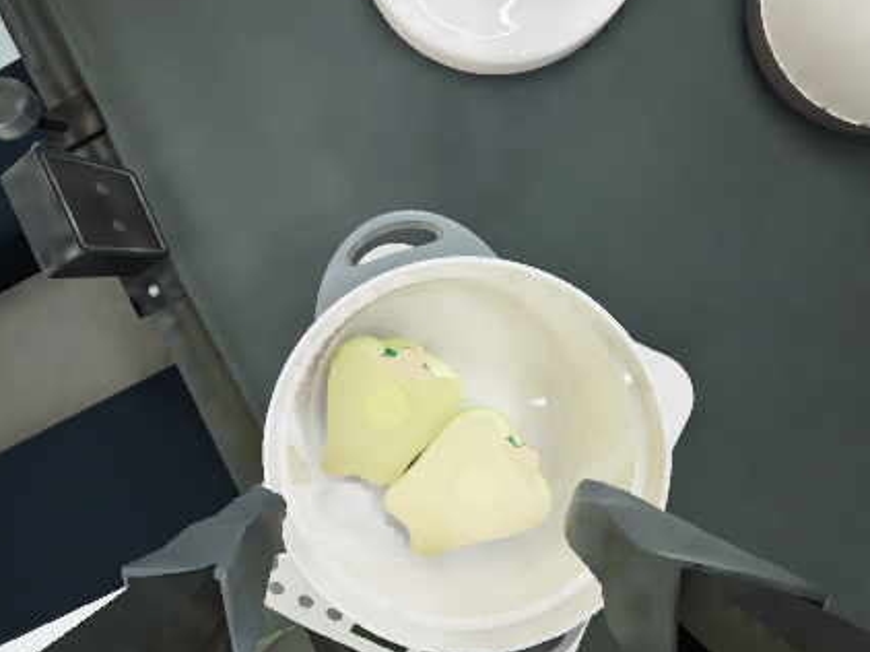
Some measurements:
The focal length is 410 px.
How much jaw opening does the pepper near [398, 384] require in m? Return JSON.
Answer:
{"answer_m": 0.046}
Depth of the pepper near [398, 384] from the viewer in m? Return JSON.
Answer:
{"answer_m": 0.147}
